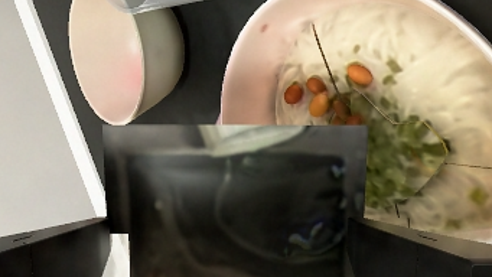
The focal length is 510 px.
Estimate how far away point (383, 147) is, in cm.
21.6
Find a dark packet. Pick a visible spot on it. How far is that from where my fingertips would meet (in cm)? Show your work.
Where the fingertips would meet: at (231, 228), depth ≈ 16.6 cm
Dark packet: at (195, 225), depth ≈ 15.9 cm
Ahead = object depth − fingertip depth = 15.9 − 16.6 = -0.7 cm
Right of the fingertips ≈ -1.1 cm
Down from the fingertips ≈ -0.3 cm
Straight-line distance = √(ahead² + right² + down²) = √((-0.7)² + (-1.1)² + (-0.3)²) = 1.3 cm
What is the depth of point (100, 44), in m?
0.41
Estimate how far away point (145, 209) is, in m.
0.16
